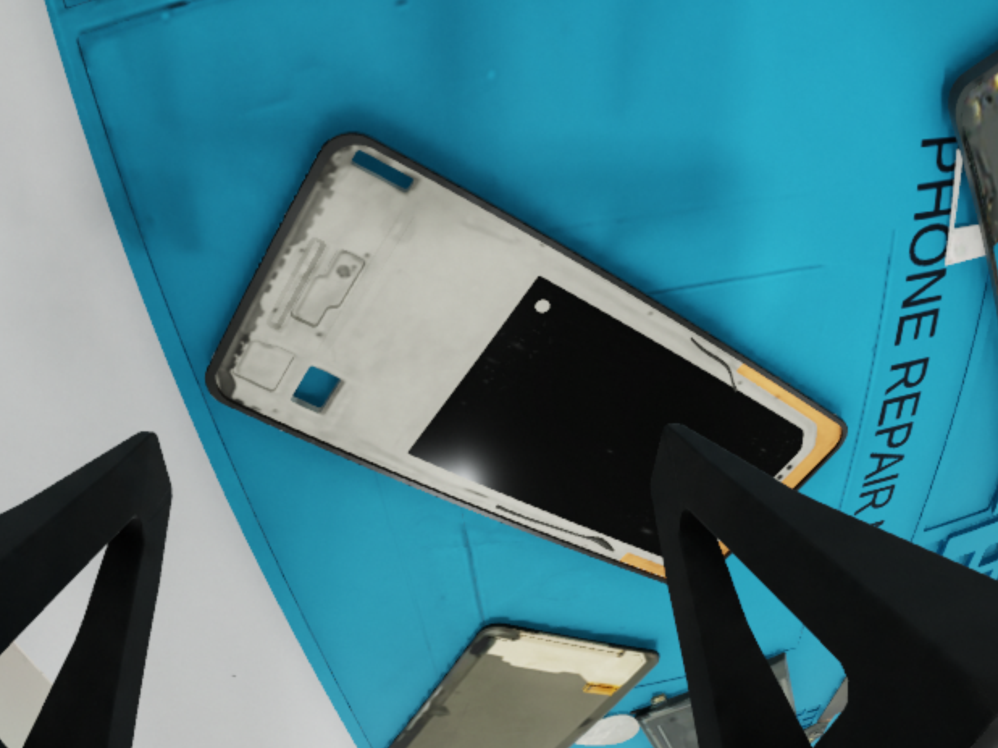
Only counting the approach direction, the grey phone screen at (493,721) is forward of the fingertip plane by 1.7 in.
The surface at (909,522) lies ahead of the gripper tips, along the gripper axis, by 1.9 in.
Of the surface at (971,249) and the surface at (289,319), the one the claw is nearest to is the surface at (289,319).
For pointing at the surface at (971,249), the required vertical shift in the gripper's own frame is up.
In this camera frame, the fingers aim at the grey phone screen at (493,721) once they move down.
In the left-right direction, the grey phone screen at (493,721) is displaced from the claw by 1.2 in right.
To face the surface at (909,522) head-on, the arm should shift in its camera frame down.
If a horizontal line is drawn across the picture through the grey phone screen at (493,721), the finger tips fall above it.
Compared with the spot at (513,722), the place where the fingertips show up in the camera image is higher.
